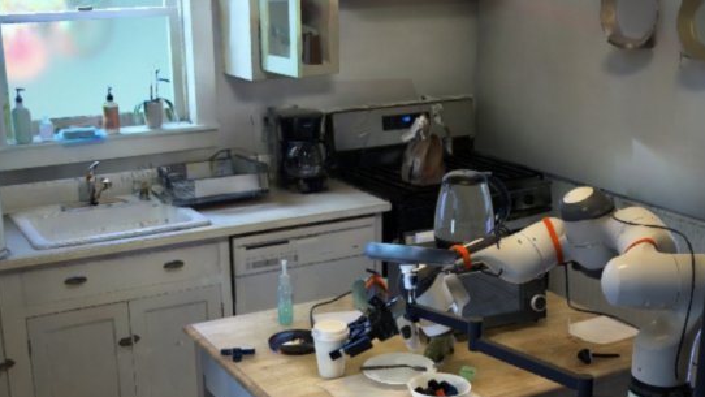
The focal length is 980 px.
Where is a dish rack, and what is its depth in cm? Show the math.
Position in the image: (177, 195)
Edge pixels: (152, 189), (257, 178)
Span in the image = sqrt((257 - 152)^2 + (189 - 178)^2) = 106 px
Real span: about 44.2 cm
Depth = focal length * real span / span in the image = 980 * 44.2 / 106 = 408.6 cm
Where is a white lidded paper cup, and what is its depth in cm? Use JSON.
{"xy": [327, 365], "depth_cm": 229.0}
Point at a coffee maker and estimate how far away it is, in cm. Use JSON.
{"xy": [301, 125], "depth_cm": 396.9}
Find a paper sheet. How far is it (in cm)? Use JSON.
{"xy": [606, 331], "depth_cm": 254.5}
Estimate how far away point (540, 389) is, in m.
2.23
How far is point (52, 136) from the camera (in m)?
3.79
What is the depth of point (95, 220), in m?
3.80
